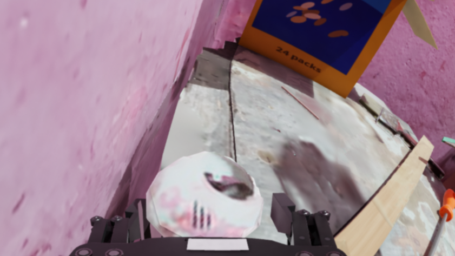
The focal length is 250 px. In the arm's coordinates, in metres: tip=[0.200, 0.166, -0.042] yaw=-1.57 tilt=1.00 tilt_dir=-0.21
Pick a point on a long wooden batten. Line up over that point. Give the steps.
Long wooden batten: at (391, 197)
Where the gripper would land: (198, 227)
Error right in the picture ~ 0.217 m
Error up in the picture ~ 0.050 m
Picture right, in the arm's axes = (cos(yaw), sin(yaw)) = (cos(-1.57), sin(-1.57)) = (0.001, -1.000)
Picture up, in the arm's axes = (-sin(yaw), cos(yaw)) = (1.000, 0.001)
Move = error right * picture right + error up * picture up = 0.217 * (0.001, -1.000) + 0.050 * (1.000, 0.001) = (0.050, -0.217) m
Goal = tip + move = (0.200, 0.166) + (0.050, -0.217) = (0.250, -0.051) m
Length of the move = sqrt(0.050**2 + (-0.217)**2) = 0.223 m
Lined up already (within 0.02 m)? 0.223 >= 0.02, so no
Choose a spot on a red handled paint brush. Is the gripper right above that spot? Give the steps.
Red handled paint brush: at (390, 122)
Where the gripper would land: (198, 227)
Error right in the picture ~ 0.359 m
Error up in the picture ~ 0.239 m
Picture right, in the arm's axes = (cos(yaw), sin(yaw)) = (cos(-1.57), sin(-1.57)) = (0.001, -1.000)
Picture up, in the arm's axes = (-sin(yaw), cos(yaw)) = (1.000, 0.001)
Move = error right * picture right + error up * picture up = 0.359 * (0.001, -1.000) + 0.239 * (1.000, 0.001) = (0.239, -0.359) m
Goal = tip + move = (0.200, 0.166) + (0.239, -0.359) = (0.439, -0.193) m
Length of the move = sqrt(0.239**2 + (-0.359)**2) = 0.431 m
Lined up (within 0.02 m)? 0.431 >= 0.02, so no
